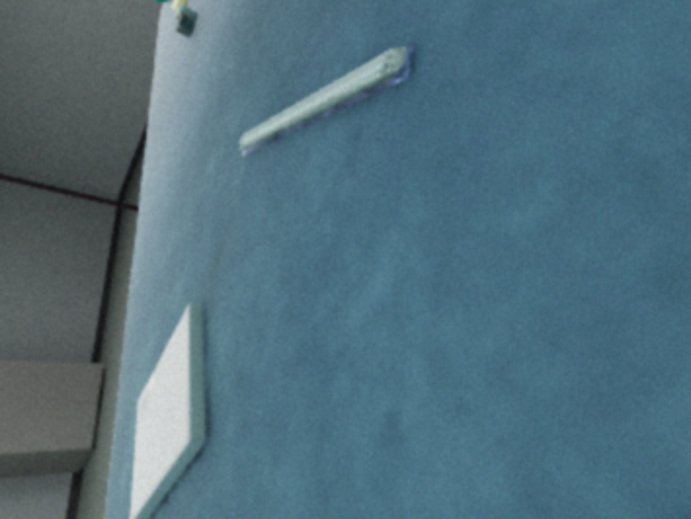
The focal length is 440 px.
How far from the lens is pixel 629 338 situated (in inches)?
3.15

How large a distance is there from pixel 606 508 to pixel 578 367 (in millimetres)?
26

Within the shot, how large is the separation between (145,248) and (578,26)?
1.825 feet

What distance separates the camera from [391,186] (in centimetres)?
16.3

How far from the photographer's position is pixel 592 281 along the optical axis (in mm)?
89

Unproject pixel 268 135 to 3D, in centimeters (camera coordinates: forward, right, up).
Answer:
(28.0, -4.0, 7.8)

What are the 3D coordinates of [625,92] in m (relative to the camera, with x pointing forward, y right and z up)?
(0.089, 0.067, 0.039)

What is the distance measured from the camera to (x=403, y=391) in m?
0.14

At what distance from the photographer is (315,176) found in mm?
222

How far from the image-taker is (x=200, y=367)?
0.29m

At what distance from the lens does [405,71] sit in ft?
0.56

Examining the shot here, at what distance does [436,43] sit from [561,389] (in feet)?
0.42

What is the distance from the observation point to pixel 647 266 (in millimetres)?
79

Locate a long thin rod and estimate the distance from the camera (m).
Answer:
(381,75), 0.175 m

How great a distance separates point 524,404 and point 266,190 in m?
0.21
